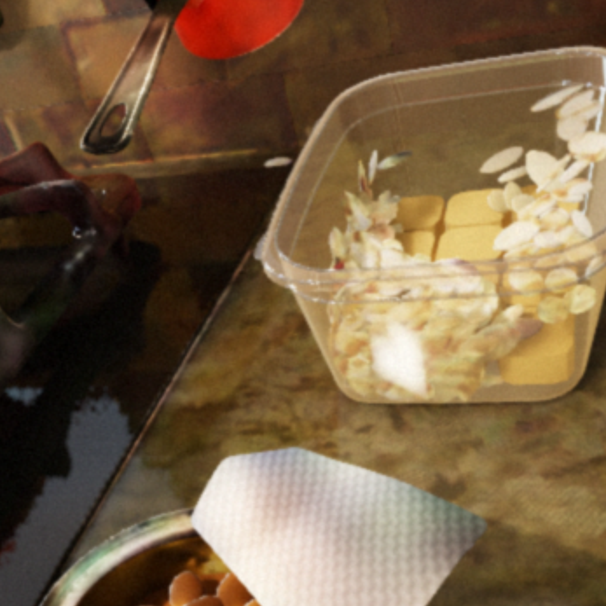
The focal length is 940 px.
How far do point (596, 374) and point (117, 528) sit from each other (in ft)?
0.61

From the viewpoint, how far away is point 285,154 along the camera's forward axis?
0.59 meters

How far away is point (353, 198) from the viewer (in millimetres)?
431

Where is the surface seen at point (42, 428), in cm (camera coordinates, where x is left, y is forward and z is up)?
(11.3, 39.8, -5.4)

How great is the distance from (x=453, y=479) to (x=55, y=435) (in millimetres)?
170

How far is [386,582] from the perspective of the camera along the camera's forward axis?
205mm

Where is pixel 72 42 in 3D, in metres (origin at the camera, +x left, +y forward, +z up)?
(0.144, 0.599, 0.160)

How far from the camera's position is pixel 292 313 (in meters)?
0.44

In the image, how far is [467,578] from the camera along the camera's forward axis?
0.29 meters

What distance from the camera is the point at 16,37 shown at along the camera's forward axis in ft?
2.00

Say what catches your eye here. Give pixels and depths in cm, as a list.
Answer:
- yellow can (297,517): 23.0 cm

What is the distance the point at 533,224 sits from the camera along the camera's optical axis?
1.238ft

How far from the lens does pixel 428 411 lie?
36.4cm
